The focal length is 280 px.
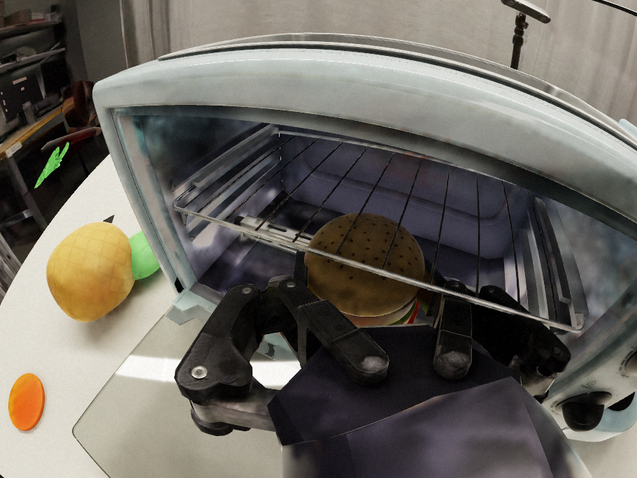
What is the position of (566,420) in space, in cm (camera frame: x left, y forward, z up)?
(-12.9, 8.4, -9.3)

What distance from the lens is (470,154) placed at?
0.061 metres

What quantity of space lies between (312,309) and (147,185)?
0.397 ft

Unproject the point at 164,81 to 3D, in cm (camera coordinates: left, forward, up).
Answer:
(5.2, 7.6, 5.4)

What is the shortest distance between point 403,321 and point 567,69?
154.8cm

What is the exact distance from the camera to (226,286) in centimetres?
21.9

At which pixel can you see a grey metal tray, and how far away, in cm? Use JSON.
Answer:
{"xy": [547, 95], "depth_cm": 5.3}

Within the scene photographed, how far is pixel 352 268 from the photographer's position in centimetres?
12.8

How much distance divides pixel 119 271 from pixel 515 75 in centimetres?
35.1

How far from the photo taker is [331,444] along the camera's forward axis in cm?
4.1

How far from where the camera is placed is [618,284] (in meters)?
0.070

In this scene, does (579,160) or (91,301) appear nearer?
(579,160)

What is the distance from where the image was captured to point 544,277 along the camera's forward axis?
13.2cm

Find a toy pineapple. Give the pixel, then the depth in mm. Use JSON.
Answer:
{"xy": [91, 261], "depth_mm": 181}

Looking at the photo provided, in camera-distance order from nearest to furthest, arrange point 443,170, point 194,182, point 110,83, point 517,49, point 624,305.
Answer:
point 624,305
point 110,83
point 194,182
point 443,170
point 517,49

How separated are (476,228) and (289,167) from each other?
191 mm

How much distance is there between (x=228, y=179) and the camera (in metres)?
0.202

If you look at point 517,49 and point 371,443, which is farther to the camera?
point 517,49

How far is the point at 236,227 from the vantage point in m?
0.140

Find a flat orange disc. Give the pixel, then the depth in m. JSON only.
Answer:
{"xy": [37, 393], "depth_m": 0.140}
